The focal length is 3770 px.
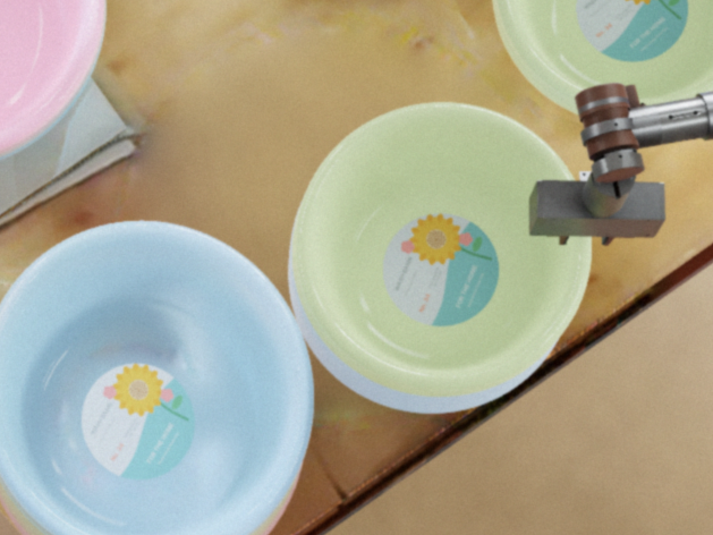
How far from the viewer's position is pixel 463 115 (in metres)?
4.460

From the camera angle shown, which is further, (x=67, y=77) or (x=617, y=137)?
(x=67, y=77)

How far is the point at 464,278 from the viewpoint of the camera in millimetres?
4547

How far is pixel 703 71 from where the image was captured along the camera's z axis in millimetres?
4702

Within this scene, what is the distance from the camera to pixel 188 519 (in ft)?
14.705

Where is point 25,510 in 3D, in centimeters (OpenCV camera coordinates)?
(-38.1, 28.0, 433.7)

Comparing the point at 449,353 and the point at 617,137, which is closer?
the point at 617,137

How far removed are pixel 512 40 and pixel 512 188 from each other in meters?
0.191

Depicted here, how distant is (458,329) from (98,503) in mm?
480

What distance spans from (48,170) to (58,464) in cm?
43.4

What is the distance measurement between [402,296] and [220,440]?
28.0 cm

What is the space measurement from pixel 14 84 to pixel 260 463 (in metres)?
0.623

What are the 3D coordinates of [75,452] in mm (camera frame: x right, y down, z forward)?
(-336, 222, 4500)

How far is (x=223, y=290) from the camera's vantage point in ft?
14.638

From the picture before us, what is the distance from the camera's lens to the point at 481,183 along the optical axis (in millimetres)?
4564

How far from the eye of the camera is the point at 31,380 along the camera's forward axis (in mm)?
4496

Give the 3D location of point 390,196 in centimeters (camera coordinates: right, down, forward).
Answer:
(4.1, -8.6, 456.6)

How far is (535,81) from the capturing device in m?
4.620

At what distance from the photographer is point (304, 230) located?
4.424 meters

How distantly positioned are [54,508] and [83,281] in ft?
0.962
